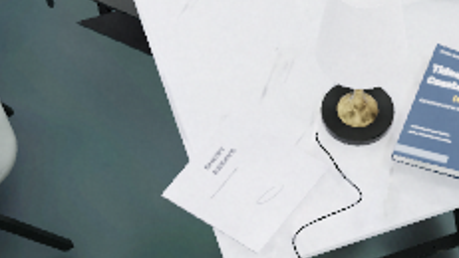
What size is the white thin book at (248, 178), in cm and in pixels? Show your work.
Real size ≈ 20.7 cm
Edge pixels: (210, 224), (281, 139)
Apparent size = √((281 - 210)² + (224 - 139)²) = 111 px
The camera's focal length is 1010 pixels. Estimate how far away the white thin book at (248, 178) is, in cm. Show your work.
Distance from the camera = focal length · real size / apparent size = 1010 · 20.7 / 111 = 188.4 cm
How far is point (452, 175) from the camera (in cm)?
173.2
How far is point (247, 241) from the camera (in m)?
1.734
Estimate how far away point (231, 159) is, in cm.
182.2
